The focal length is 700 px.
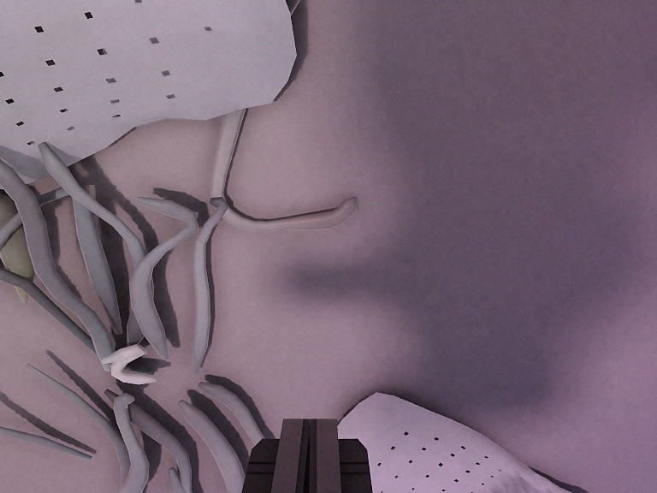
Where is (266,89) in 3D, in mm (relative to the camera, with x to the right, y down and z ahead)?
(-21, -53, 237)

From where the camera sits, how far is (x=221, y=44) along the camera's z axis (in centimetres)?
21.2

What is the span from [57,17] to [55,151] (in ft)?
0.176

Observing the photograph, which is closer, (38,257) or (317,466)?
(317,466)

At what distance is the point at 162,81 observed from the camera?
0.226 m

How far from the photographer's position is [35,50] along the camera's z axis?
0.681ft

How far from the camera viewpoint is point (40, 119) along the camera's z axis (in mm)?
227

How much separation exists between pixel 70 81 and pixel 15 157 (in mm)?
36

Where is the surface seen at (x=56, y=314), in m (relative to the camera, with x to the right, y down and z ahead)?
(-0.107, 0.027, 0.276)

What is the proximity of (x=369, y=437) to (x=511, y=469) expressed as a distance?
0.087 m

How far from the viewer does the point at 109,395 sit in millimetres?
307

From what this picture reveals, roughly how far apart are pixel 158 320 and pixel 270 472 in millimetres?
139

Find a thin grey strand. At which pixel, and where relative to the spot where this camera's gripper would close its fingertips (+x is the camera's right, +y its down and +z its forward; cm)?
[289,223], offset (-1.1, -6.3, 10.1)

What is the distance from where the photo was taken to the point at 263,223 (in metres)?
0.274

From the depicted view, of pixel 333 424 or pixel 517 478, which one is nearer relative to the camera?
pixel 333 424

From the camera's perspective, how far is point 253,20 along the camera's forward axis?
0.686 ft

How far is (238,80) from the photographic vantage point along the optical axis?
22.8cm

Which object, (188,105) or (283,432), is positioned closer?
(283,432)
